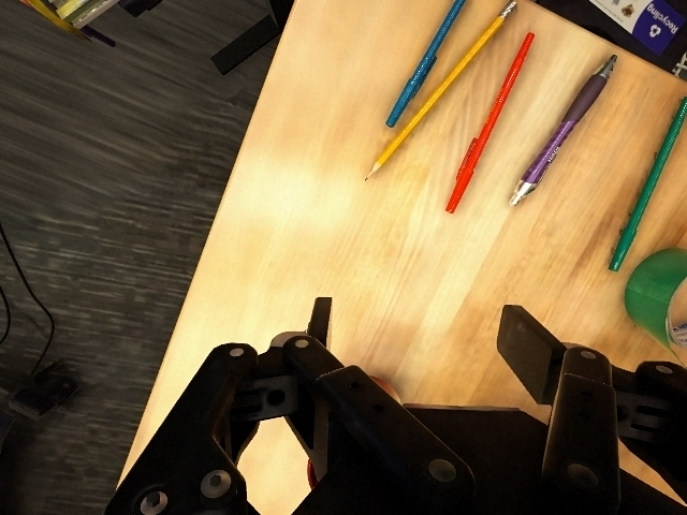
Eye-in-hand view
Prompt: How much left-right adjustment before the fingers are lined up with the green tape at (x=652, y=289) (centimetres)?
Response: right: 23.0

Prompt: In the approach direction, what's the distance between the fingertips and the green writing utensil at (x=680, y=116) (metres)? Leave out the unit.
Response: 0.186

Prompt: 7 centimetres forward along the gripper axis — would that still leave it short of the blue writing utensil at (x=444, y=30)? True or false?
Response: true

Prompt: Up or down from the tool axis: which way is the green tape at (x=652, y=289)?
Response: down

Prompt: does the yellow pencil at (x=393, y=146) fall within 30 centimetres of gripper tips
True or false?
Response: true

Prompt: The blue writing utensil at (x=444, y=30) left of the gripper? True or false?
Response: false

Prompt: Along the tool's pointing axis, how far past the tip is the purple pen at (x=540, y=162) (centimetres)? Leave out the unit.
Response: 17.3

